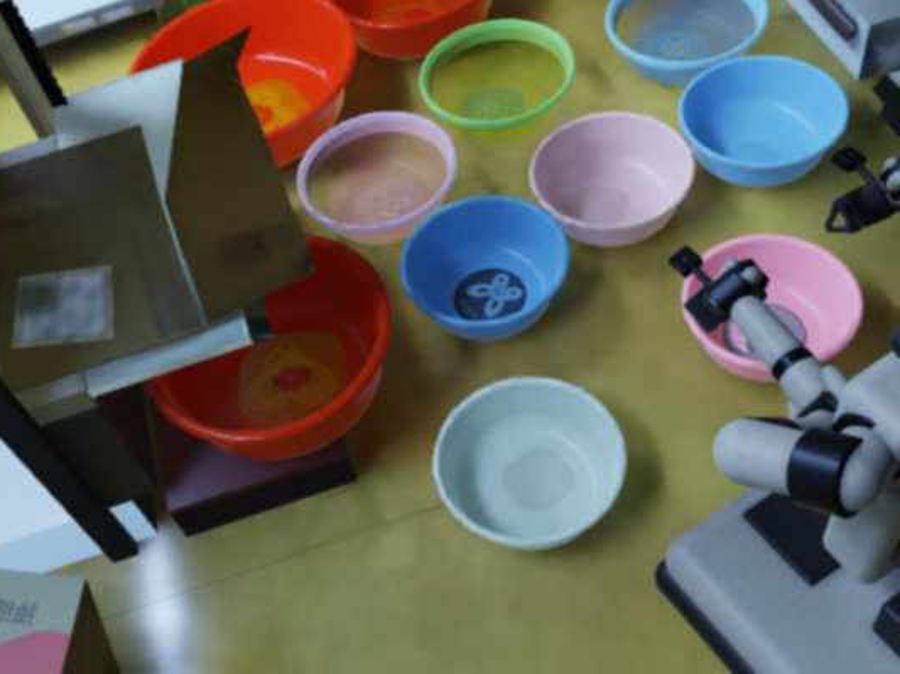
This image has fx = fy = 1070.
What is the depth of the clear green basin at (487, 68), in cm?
270.6
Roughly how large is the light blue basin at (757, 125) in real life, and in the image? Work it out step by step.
Real size: about 34.0 cm
Opposite edges: (679, 121), (847, 121)
Apparent size = 847 - 679 = 168 px
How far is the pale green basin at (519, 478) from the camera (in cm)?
195.2
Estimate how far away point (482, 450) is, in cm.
209.1
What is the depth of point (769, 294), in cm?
218.0
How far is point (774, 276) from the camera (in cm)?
217.3
